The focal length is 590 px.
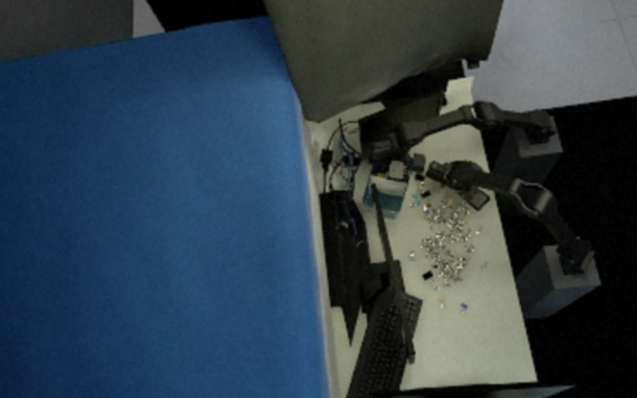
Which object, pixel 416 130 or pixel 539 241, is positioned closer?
pixel 416 130

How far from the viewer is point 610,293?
263.3cm

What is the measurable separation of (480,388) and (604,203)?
1598 millimetres

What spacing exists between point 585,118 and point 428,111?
4.288ft

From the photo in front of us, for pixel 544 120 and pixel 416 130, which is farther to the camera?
pixel 544 120

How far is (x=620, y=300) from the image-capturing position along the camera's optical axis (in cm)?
261.9

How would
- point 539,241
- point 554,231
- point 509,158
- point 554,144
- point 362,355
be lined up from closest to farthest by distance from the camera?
point 554,231 → point 362,355 → point 554,144 → point 509,158 → point 539,241

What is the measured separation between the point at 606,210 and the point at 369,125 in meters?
1.437

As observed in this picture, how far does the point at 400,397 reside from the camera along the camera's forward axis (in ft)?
5.021

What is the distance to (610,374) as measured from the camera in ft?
8.308

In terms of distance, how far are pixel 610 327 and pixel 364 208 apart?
1280mm

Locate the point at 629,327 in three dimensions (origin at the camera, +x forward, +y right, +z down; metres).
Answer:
(2.580, 1.286, 0.531)

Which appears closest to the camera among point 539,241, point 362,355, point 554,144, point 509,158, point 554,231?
point 554,231

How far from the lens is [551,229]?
1.770 meters

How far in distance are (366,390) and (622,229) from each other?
1512mm

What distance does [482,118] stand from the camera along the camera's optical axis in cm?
183.7

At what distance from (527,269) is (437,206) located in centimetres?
46.6

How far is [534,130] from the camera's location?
1.985 m

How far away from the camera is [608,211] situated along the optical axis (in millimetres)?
2744

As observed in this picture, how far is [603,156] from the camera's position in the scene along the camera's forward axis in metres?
2.828

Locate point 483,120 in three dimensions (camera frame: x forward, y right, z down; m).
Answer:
(1.832, 0.503, -0.241)

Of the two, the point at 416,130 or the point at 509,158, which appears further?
the point at 509,158

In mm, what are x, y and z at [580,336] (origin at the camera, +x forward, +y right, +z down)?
(2591, 1095, 572)
